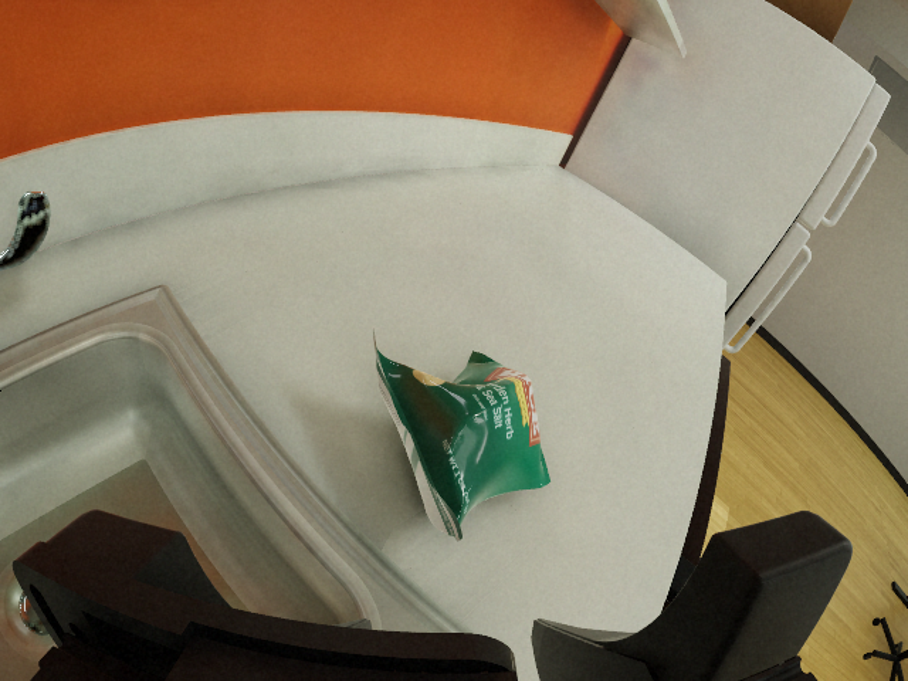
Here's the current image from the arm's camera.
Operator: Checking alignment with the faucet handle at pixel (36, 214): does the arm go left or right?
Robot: Left.
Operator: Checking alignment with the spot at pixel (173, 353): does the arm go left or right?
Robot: Left.
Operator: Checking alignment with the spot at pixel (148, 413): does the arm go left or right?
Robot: Left.
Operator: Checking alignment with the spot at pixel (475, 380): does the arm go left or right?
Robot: Right.
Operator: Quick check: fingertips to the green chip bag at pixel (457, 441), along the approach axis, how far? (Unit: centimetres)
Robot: Roughly 10.0 centimetres.
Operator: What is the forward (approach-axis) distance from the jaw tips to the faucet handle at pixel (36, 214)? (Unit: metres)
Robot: Roughly 0.092 metres.
